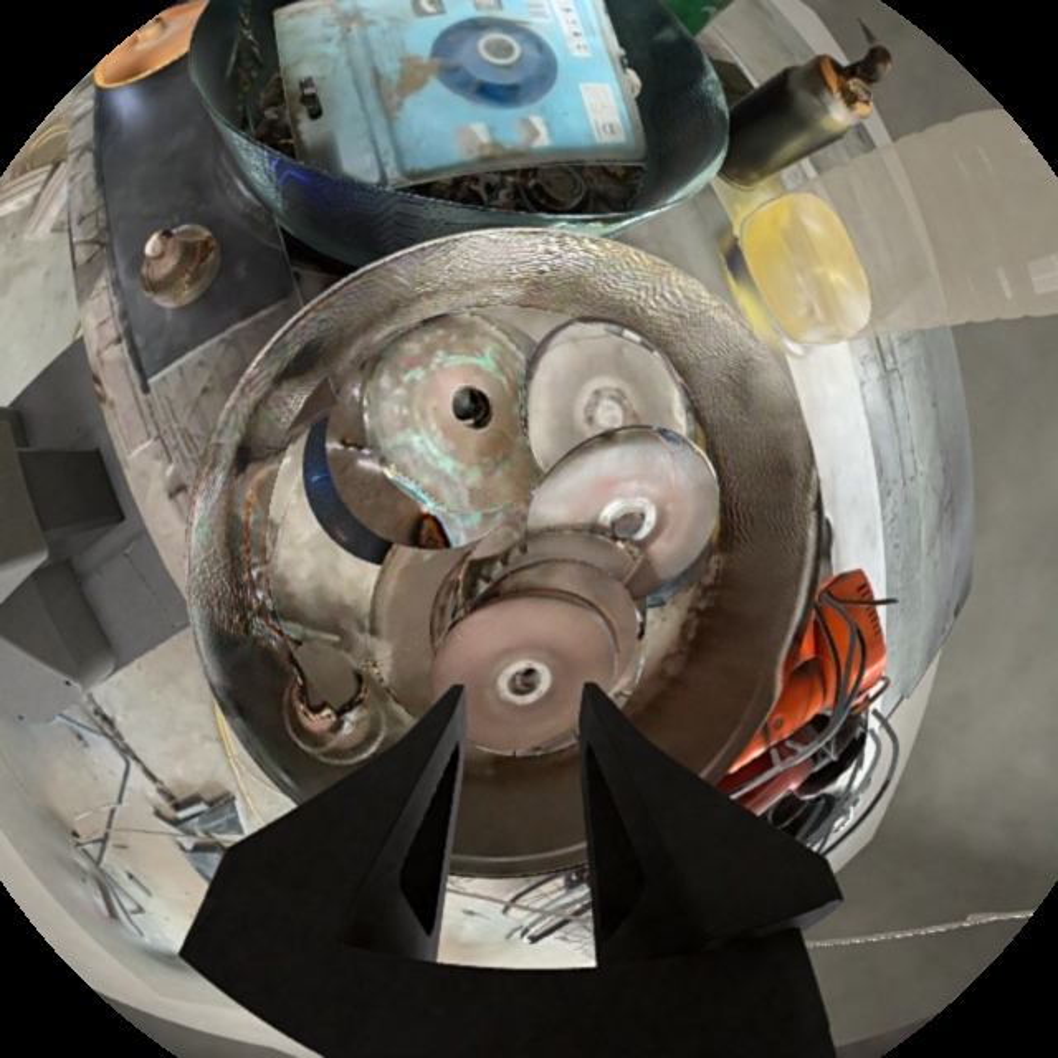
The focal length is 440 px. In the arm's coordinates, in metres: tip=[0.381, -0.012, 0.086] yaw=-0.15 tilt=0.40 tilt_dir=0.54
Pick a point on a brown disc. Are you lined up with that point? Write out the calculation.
Brown disc: at (610, 609)
Where the gripper would land: (451, 582)
Offset right in the image ≈ 0.081 m
Offset up in the image ≈ -0.012 m
Image right, in the arm's axes = (cos(yaw), sin(yaw)) = (cos(-0.15), sin(-0.15)) = (0.989, -0.149)
Image up, in the arm's axes = (-sin(yaw), cos(yaw)) = (0.149, 0.989)
Move = offset right · image right + offset up · image up = 0.081 · (0.989, -0.149) + (-0.012) · (0.149, 0.989) = (0.078, -0.024) m
Target = tip + move = (0.381, -0.012) + (0.078, -0.024) = (0.459, -0.036) m
Distance to move = √(0.078² + (-0.024)²) = 0.082 m
Lined up (within 0.02 m)? 0.082 ≥ 0.02, so no
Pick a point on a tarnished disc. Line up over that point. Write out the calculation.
Tarnished disc: at (470, 481)
Where the gripper would land: (451, 582)
Offset right in the image ≈ 0.006 m
Offset up in the image ≈ 0.053 m
Image right, in the arm's axes = (cos(yaw), sin(yaw)) = (cos(-0.15), sin(-0.15)) = (0.989, -0.149)
Image up, in the arm's axes = (-sin(yaw), cos(yaw)) = (0.149, 0.989)
Move = offset right · image right + offset up · image up = 0.006 · (0.989, -0.149) + 0.053 · (0.149, 0.989) = (0.014, 0.052) m
Target = tip + move = (0.381, -0.012) + (0.014, 0.052) = (0.395, 0.040) m
Distance to move = √(0.014² + 0.052²) = 0.054 m
Lined up to begin with (within 0.02 m)? 0.054 ≥ 0.02, so no
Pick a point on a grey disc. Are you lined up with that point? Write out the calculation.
Grey disc: at (643, 463)
Where the gripper would land: (451, 582)
Offset right in the image ≈ 0.080 m
Offset up in the image ≈ 0.065 m
Image right, in the arm's axes = (cos(yaw), sin(yaw)) = (cos(-0.15), sin(-0.15)) = (0.989, -0.149)
Image up, in the arm's axes = (-sin(yaw), cos(yaw)) = (0.149, 0.989)
Move = offset right · image right + offset up · image up = 0.080 · (0.989, -0.149) + 0.065 · (0.149, 0.989) = (0.089, 0.052) m
Target = tip + move = (0.381, -0.012) + (0.089, 0.052) = (0.470, 0.040) m
Distance to move = √(0.089² + 0.052²) = 0.103 m
Lined up (within 0.02 m)? 0.103 ≥ 0.02, so no
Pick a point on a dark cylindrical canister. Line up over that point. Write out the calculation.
Dark cylindrical canister: at (797, 129)
Where the gripper would land: (451, 582)
Offset right in the image ≈ 0.181 m
Offset up in the image ≈ 0.294 m
Image right, in the arm's axes = (cos(yaw), sin(yaw)) = (cos(-0.15), sin(-0.15)) = (0.989, -0.149)
Image up, in the arm's axes = (-sin(yaw), cos(yaw)) = (0.149, 0.989)
Move = offset right · image right + offset up · image up = 0.181 · (0.989, -0.149) + 0.294 · (0.149, 0.989) = (0.223, 0.264) m
Target = tip + move = (0.381, -0.012) + (0.223, 0.264) = (0.604, 0.252) m
Distance to move = √(0.223² + 0.264²) = 0.346 m
Lined up to begin with (within 0.02 m)? 0.346 ≥ 0.02, so no
